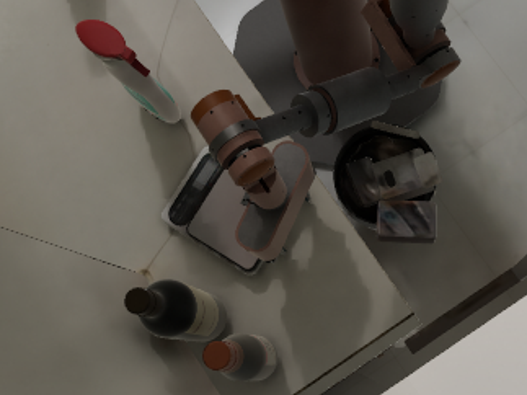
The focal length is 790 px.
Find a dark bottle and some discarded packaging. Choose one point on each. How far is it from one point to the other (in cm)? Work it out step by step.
Dark bottle: pixel (180, 320), depth: about 94.1 cm
Discarded packaging: pixel (398, 214), depth: about 162.0 cm
Gap in the image plane: about 39.3 cm
Depth gap = 162.0 - 94.1 = 67.9 cm
Distance = sqrt(gap in the image plane^2 + depth gap^2) = sqrt(39.3^2 + 67.9^2) = 78.5 cm
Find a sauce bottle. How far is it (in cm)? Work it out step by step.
Position in the image: (237, 366)
Opposite edges: (239, 332), (239, 380)
Apparent size = 380 - 332 = 48 px
Actual size: about 5.9 cm
Distance = focal length * actual size / apparent size = 790 * 5.9 / 48 = 97.1 cm
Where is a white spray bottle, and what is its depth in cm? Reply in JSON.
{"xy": [152, 103], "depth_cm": 110.5}
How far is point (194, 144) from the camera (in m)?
1.190
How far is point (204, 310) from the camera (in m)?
1.009
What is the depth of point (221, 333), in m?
1.149
